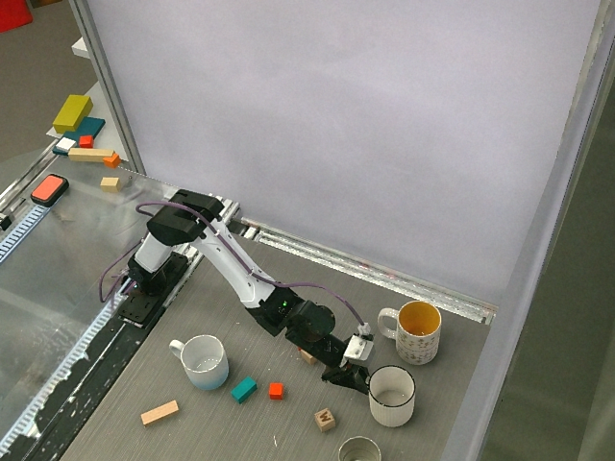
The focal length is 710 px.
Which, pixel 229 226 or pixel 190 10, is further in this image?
pixel 229 226

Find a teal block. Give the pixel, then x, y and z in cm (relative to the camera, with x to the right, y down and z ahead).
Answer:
(241, 394), at (-13.4, 33.4, 145.5)

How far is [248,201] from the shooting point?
70.70 inches

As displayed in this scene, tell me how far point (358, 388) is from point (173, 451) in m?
0.389

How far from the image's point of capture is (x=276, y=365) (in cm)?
151.9

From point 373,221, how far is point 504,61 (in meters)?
0.558

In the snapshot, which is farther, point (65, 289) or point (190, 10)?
point (65, 289)

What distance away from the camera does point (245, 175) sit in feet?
5.640

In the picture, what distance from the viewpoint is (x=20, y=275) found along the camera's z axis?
5.633 feet

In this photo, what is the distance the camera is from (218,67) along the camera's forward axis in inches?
58.32

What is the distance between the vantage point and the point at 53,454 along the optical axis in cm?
142.6

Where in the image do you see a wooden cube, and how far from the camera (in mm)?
[324, 420], 1402 mm

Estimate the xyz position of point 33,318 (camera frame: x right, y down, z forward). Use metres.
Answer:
(-0.629, 0.202, 1.635)

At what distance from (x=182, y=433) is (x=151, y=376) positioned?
0.152 m

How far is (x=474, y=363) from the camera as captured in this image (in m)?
1.490

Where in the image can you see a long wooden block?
(160, 410)

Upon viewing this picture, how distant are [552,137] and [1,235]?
1337 millimetres

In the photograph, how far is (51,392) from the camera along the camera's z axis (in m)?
1.509

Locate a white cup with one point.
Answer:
(394,391)

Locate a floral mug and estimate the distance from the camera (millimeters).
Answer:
[410,317], 1498 millimeters

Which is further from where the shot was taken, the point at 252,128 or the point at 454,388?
the point at 252,128

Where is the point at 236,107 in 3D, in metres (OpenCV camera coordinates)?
(-0.153, -0.268, 1.547)
